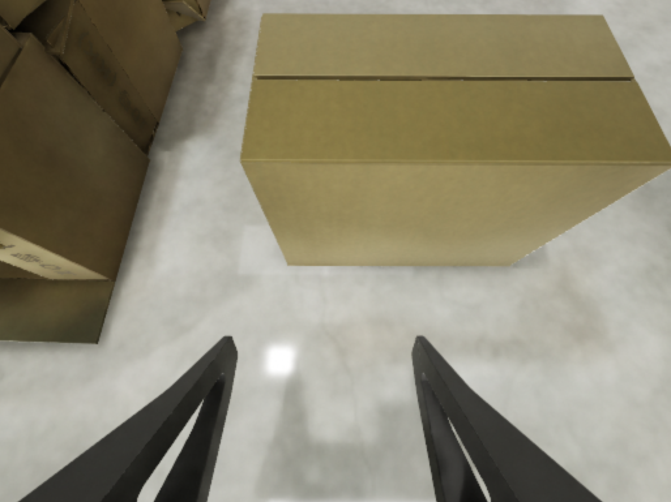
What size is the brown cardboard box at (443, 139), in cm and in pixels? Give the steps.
Real size ≈ 17.6 cm
Opposite edges: (242, 139), (667, 139)
Apparent size = 667 - 242 = 425 px
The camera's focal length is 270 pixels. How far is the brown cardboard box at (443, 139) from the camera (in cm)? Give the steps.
Depth = focal length * real size / apparent size = 270 * 17.6 / 425 = 11.2 cm
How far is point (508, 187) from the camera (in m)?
0.123
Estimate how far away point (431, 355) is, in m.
0.103
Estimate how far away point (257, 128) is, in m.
0.116
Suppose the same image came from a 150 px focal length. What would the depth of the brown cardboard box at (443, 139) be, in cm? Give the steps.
Depth = focal length * real size / apparent size = 150 * 17.6 / 425 = 6.2 cm
